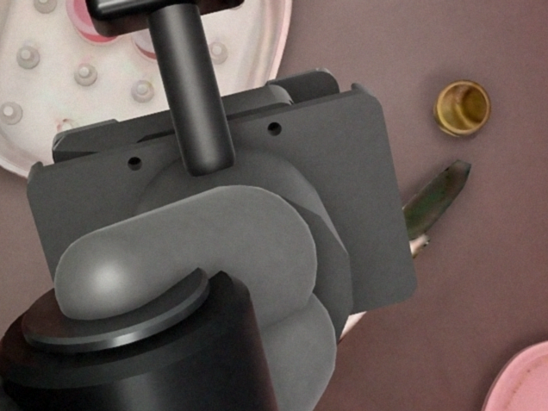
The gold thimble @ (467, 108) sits 61 cm from the camera.
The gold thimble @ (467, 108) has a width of 2 cm.
